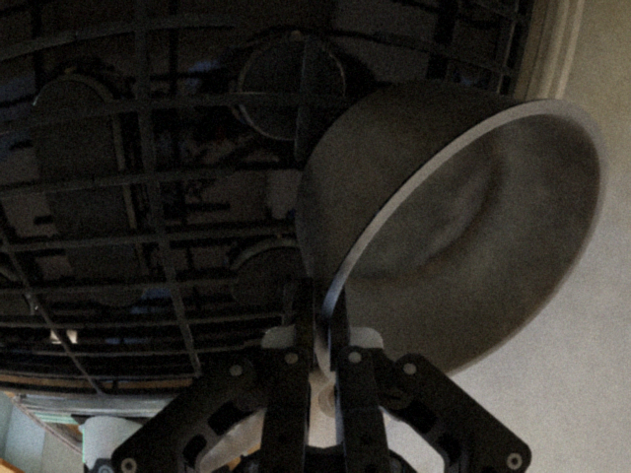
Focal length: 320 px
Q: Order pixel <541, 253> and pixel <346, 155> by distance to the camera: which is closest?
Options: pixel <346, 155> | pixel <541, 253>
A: pixel <346, 155>
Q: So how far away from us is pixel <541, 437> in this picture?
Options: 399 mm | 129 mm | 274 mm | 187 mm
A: 274 mm
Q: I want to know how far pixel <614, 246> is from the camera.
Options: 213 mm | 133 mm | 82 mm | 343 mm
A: 213 mm
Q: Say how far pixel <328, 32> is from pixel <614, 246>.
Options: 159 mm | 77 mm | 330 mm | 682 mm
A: 330 mm
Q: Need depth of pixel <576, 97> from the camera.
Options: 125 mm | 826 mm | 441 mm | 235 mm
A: 235 mm
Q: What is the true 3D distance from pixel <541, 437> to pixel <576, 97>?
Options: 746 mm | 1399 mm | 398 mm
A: 398 mm
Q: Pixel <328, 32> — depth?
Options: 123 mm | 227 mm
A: 227 mm
